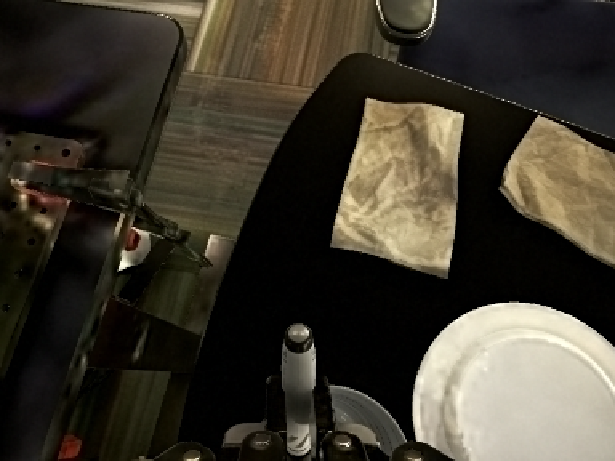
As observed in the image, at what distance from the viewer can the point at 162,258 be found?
3.585 feet

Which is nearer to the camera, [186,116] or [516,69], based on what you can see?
[516,69]

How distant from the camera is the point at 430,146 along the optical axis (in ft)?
1.392

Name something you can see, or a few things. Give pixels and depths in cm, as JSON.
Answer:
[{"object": "beige rectangular sheet", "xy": [583, 186], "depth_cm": 42.2}]

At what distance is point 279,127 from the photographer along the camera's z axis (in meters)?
1.248

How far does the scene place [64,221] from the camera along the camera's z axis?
33.1 centimetres

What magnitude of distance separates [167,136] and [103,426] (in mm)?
774

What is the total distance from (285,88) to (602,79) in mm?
804

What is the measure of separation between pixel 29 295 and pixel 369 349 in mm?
271

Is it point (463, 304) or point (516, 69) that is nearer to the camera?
point (463, 304)

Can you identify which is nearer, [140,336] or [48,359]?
[48,359]

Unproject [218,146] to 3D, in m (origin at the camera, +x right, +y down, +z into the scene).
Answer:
(-0.256, -0.240, 1.227)

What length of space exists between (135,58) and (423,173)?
288 millimetres

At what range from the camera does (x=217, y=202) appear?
3.842 ft

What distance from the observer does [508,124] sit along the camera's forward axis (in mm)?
451

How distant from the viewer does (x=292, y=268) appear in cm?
40.0

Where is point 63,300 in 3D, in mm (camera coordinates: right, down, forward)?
(-181, 52, 311)

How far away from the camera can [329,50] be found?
1.337m
